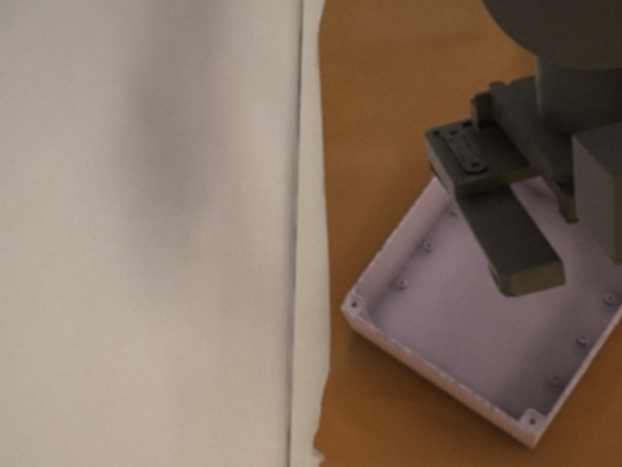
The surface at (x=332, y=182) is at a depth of 62.9 cm.
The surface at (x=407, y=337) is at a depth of 57.1 cm.
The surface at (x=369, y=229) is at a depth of 60.9 cm.
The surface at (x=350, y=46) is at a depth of 67.1 cm.
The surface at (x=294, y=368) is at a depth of 58.5 cm.
